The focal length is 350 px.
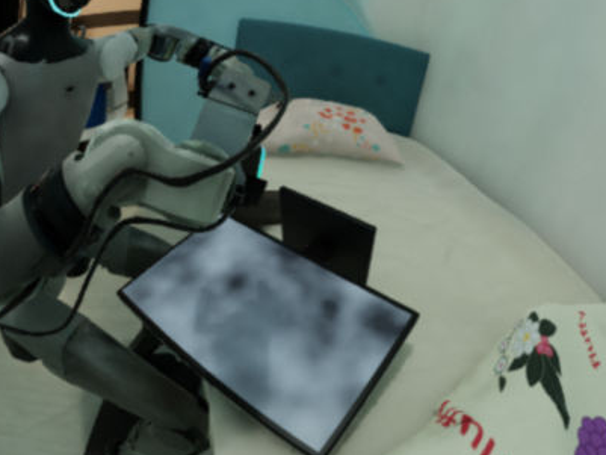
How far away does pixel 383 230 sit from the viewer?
824 millimetres

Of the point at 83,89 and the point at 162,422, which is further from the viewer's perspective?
the point at 162,422

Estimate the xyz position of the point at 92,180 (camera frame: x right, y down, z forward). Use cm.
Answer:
(-13.0, -3.2, 18.7)

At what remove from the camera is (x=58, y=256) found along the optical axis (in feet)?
0.63

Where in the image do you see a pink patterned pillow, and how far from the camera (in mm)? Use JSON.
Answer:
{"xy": [354, 135], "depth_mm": 1221}

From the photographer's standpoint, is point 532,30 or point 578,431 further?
point 532,30

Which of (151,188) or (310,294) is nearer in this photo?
(151,188)

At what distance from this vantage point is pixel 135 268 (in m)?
0.67

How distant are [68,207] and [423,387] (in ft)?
1.54

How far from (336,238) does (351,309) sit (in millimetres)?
127

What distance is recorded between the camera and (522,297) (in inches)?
25.77

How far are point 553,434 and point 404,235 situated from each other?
1.976 feet

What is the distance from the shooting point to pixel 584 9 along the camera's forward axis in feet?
2.10

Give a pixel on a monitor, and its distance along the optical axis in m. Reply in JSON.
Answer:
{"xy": [304, 348], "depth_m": 0.417}

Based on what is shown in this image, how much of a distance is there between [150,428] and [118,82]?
1.74m

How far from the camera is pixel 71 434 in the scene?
2.120 ft

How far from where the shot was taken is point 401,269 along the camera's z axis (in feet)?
2.25

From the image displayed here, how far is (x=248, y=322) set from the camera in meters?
0.45

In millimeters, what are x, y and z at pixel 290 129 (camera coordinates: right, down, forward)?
(-46, -339, 1166)
